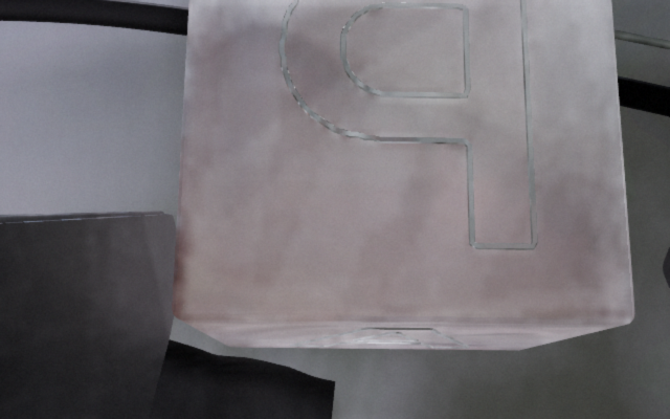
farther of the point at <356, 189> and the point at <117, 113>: The point at <117, 113>.
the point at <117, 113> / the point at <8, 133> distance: 1.8 cm.
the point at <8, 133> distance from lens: 13.7 cm.
